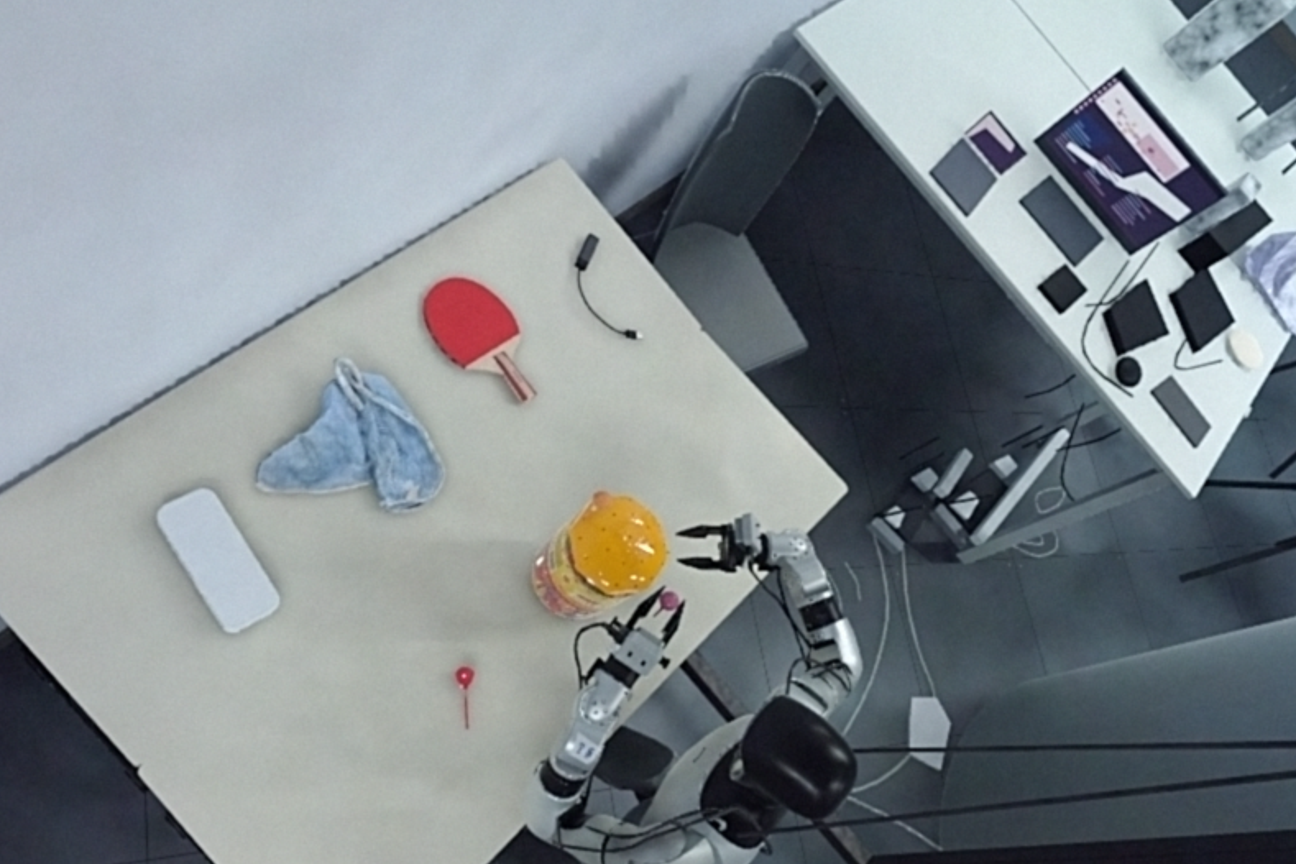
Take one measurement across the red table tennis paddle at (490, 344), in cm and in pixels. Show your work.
Real size ≈ 22.7 cm
Edge pixels: (432, 286), (528, 382)
Size in pixels = √((528 - 432)² + (382 - 286)²) = 136 px
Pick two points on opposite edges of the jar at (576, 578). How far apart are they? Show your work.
Real size ≈ 13.9 cm
Edge pixels: (550, 537), (598, 614)
Size in pixels = √((598 - 550)² + (614 - 537)²) = 91 px
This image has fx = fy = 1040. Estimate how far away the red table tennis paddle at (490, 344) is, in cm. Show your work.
Depth = focal length · real size / size in pixels = 1040 · 22.7 / 136 = 173.6 cm
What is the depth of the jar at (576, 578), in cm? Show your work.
Depth = focal length · real size / size in pixels = 1040 · 13.9 / 91 = 158.9 cm
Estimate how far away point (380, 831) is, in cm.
142.1
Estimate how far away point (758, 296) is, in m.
2.515
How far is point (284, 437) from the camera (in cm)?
155.1
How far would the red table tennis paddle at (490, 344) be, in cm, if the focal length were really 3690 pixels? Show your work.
Depth = focal length · real size / size in pixels = 3690 · 22.7 / 136 = 615.9 cm
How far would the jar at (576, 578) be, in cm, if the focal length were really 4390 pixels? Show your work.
Depth = focal length · real size / size in pixels = 4390 · 13.9 / 91 = 670.6 cm
